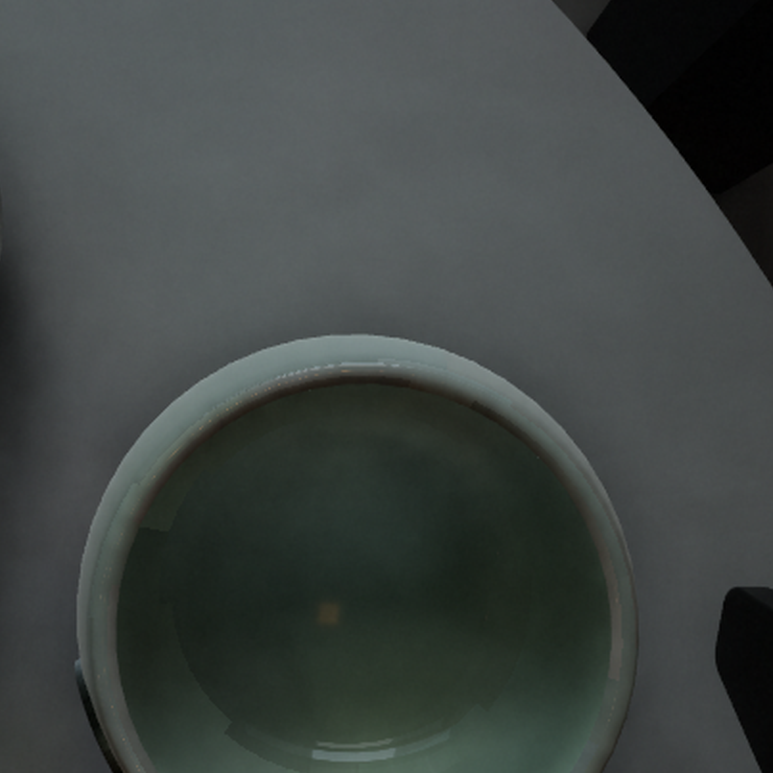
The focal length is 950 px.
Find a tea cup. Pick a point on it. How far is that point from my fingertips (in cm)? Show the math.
Where the fingertips would meet: at (347, 626), depth ≈ 11.0 cm
Tea cup: at (348, 582), depth ≈ 13.6 cm
Ahead = object depth - fingertip depth = 13.6 - 11.0 = 2.6 cm
Right of the fingertips ≈ 0.2 cm
Down from the fingertips ≈ -0.1 cm
Total distance = √(ahead² + right² + down²) = √(2.6² + 0.2² + (-0.1)²) = 2.6 cm
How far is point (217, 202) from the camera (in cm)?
14.1
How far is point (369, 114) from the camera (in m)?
0.14
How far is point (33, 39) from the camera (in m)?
0.14
